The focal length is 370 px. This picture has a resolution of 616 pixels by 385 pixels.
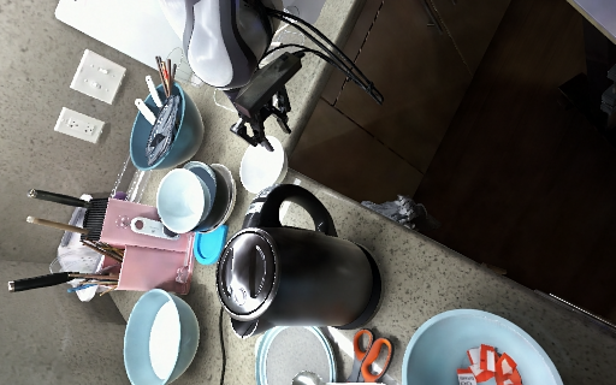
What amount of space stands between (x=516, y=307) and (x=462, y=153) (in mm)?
1063

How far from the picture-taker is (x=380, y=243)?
64.7 centimetres

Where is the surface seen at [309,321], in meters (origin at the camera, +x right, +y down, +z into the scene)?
(0.003, 0.187, 0.537)

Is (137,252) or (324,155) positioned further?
(324,155)

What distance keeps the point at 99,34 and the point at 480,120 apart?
133.1 centimetres

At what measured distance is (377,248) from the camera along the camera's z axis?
2.129 ft

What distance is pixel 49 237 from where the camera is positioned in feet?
3.755

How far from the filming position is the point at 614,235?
1128mm

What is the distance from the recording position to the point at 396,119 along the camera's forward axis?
1154 mm

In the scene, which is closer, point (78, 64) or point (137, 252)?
point (137, 252)

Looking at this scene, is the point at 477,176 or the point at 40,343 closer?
the point at 40,343

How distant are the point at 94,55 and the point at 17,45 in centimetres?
17.2

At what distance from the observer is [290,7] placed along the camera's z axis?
1.202 metres

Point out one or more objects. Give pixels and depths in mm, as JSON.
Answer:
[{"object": "kettle", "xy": [311, 278], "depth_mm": 497}, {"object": "black handled utensil", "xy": [15, 288], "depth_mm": 764}, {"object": "pink utensil holder", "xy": [148, 273], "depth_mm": 873}, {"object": "light blue bowl", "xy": [437, 338], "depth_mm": 513}]

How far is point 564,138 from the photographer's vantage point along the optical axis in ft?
4.154

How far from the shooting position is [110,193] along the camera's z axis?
122.0cm

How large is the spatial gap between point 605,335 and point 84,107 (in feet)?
4.138

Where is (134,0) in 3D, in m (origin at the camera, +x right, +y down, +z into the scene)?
(-0.484, -0.534, 1.032)
